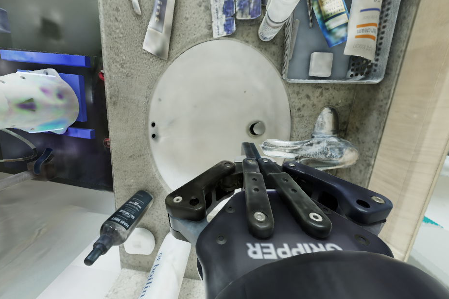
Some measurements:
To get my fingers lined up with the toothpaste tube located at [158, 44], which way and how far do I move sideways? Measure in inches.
6.3 left
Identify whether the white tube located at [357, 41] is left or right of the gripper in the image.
right
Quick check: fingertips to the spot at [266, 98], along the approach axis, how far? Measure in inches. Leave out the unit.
12.5
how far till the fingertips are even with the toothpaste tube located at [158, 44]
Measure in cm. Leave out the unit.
21.9
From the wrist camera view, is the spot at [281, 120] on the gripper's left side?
No.
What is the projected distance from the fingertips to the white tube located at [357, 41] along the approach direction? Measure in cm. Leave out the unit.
14.1
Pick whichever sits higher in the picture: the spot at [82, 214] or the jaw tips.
The jaw tips.
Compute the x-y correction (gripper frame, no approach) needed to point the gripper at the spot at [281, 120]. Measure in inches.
5.5 right / 1.5 down
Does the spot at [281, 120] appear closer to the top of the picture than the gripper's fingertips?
Yes.
